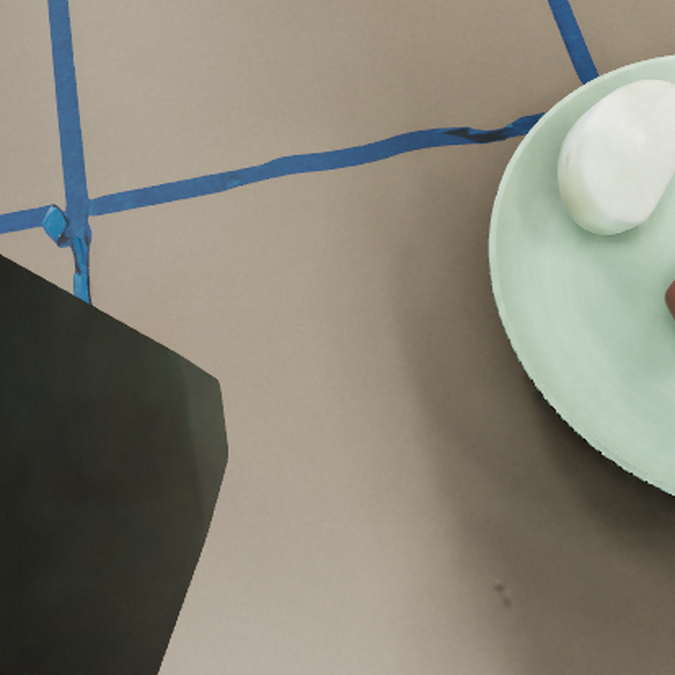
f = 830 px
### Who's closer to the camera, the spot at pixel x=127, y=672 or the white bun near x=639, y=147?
the spot at pixel x=127, y=672

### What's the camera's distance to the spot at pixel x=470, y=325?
roughly 13.3 in

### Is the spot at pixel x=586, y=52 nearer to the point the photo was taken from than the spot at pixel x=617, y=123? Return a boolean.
false

